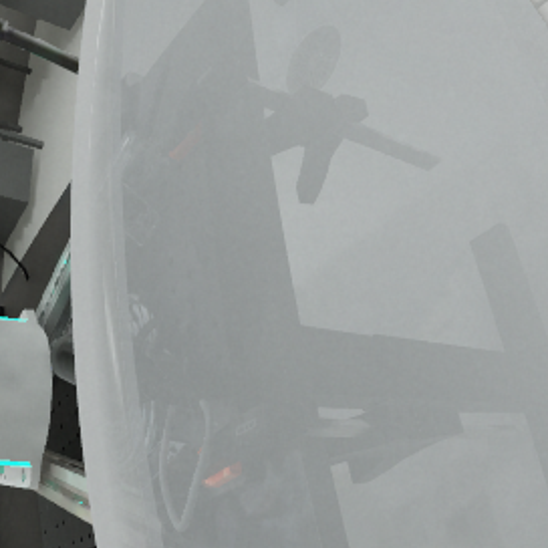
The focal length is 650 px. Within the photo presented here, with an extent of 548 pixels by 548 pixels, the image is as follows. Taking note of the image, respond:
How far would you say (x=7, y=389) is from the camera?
1.847 ft

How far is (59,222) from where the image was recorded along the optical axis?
2.752 ft

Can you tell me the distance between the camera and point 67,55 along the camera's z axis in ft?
2.152

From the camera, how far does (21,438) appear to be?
1.871 ft

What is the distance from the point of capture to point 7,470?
656 mm

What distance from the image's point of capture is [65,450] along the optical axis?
26.09 inches

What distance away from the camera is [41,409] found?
1.885 ft
